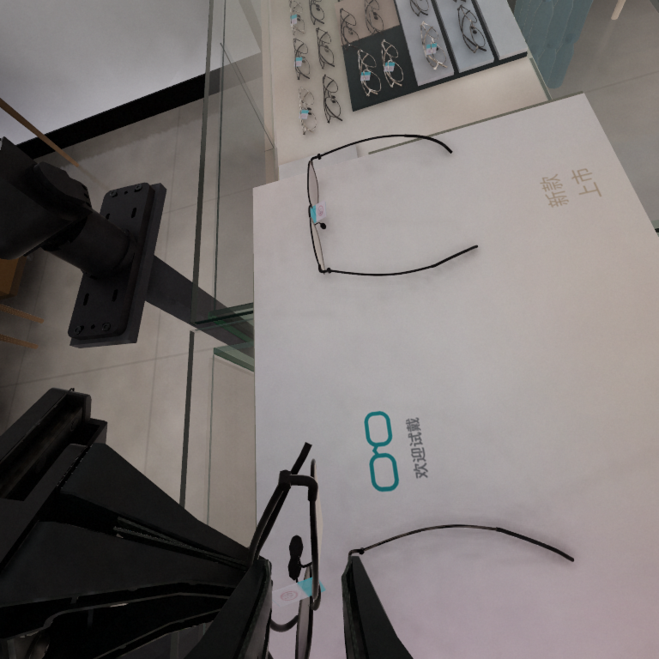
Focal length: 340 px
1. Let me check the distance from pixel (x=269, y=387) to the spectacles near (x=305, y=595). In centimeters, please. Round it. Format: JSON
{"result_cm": 18}
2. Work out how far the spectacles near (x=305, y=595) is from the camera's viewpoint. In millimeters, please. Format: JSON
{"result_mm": 134}
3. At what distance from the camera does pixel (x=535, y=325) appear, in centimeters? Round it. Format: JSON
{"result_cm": 26}
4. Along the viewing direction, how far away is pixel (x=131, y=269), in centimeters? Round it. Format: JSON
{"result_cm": 38}
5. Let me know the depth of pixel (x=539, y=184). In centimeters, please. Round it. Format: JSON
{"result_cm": 30}
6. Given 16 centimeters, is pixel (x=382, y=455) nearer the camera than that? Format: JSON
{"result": false}
